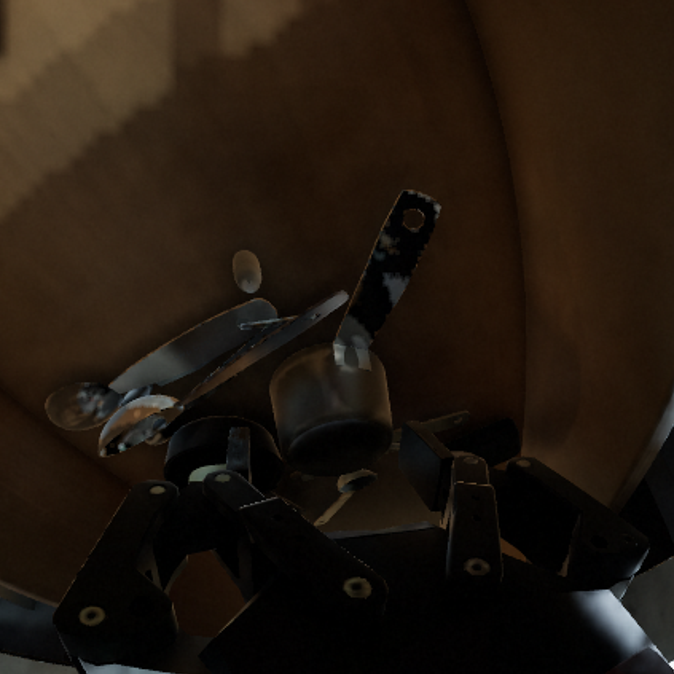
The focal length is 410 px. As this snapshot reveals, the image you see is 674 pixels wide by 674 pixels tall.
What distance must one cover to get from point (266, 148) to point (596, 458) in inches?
6.42

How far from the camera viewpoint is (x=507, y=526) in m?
0.124

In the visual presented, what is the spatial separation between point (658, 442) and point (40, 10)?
0.223 meters

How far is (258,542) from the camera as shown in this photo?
8.1 cm

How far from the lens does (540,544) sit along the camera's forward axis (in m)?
0.106

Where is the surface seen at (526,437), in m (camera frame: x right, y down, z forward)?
(0.125, 0.061, 0.242)

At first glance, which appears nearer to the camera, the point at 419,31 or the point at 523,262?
the point at 419,31

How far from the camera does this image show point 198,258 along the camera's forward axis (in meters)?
0.136

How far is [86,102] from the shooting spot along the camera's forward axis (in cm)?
9.3

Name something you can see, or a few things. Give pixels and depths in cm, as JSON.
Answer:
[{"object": "metal measuring cup", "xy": [333, 405], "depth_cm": 15.1}]

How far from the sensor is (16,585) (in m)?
0.114

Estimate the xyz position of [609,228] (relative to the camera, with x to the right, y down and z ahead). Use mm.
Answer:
(71, -29, 89)

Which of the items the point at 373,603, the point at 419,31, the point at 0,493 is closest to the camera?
the point at 373,603

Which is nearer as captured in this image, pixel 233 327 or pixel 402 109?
pixel 402 109

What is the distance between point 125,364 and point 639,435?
0.196 m

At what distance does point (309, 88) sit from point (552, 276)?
0.103 meters

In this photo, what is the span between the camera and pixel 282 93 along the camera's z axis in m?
0.106

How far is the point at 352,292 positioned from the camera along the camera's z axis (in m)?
0.158
